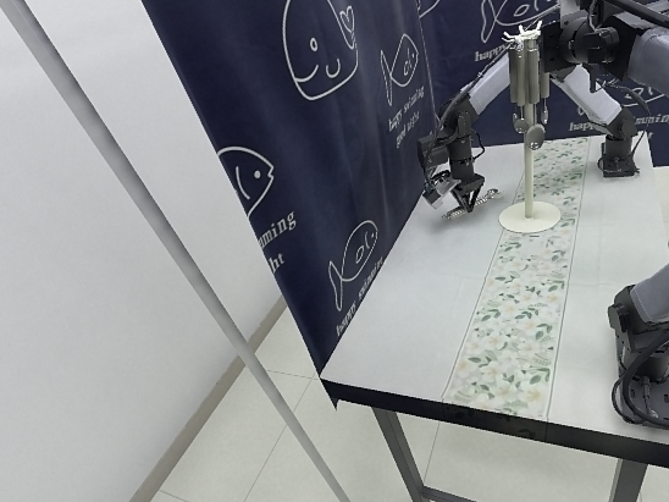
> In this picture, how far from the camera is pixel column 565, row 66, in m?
about 0.599 m
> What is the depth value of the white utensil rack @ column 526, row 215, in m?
about 0.986 m
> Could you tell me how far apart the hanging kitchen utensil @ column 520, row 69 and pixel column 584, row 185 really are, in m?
about 0.422 m
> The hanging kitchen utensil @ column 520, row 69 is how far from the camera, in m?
about 0.794 m
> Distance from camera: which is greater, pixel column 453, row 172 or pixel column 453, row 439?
pixel column 453, row 439
